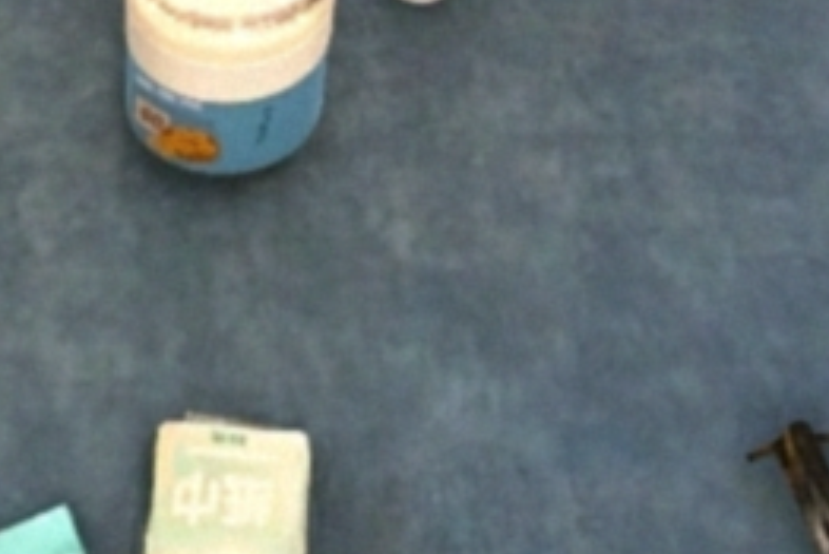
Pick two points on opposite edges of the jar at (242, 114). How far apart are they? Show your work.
True span ~ 7.3 cm
Edges: (126, 108), (319, 118)
Span in pixels = sqrt((319 - 126)**2 + (118 - 108)**2) = 193 px
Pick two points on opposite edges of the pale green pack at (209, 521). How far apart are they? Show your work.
True span ~ 5.0 cm
Edges: (152, 513), (303, 535)
Span in pixels = sqrt((303 - 152)**2 + (535 - 513)**2) = 153 px
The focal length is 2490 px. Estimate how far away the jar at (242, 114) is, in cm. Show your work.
Distance = focal length * true span / span in pixels = 2490 * 7.3 / 193 = 94.2 cm
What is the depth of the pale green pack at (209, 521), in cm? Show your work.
Distance = focal length * true span / span in pixels = 2490 * 5.0 / 153 = 81.4 cm
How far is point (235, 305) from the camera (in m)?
0.903
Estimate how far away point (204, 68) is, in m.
0.890
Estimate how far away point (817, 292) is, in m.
0.896
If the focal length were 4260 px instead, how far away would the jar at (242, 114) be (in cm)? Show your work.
Distance = focal length * true span / span in pixels = 4260 * 7.3 / 193 = 161.1 cm
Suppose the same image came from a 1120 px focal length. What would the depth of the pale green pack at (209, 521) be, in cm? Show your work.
Distance = focal length * true span / span in pixels = 1120 * 5.0 / 153 = 36.6 cm
